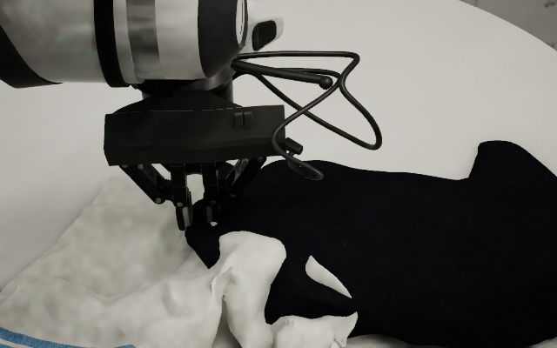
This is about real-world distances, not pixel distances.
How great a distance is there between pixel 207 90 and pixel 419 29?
53.9 centimetres

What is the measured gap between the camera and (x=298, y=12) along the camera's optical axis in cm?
124.7

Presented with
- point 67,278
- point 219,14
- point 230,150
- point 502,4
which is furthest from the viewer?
point 502,4

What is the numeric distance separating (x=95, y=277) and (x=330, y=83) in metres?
0.295

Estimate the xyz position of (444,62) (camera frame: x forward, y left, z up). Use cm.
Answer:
(114.9, -19.8, 13.3)

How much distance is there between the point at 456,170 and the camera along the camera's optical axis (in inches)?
39.08

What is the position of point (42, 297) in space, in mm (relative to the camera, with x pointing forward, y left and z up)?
(816, 200, -104)

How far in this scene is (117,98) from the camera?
43.53 inches

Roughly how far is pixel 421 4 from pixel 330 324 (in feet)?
1.993

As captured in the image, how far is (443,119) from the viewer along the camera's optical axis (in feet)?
3.479

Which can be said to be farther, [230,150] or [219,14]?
[230,150]

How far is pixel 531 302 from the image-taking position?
782 millimetres

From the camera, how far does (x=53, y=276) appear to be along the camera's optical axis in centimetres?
84.2

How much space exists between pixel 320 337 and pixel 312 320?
1.6 cm

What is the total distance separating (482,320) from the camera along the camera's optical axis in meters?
0.776

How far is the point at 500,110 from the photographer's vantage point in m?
1.071

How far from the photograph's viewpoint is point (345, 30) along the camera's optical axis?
1.210 m

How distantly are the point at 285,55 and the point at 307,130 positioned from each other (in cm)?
31.7

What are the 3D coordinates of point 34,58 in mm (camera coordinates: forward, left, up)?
(610, 155, 73)

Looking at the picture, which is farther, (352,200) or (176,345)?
(352,200)

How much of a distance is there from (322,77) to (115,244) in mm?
290

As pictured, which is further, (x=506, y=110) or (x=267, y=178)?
(x=506, y=110)

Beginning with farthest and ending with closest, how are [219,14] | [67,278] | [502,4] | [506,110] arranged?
1. [502,4]
2. [506,110]
3. [67,278]
4. [219,14]
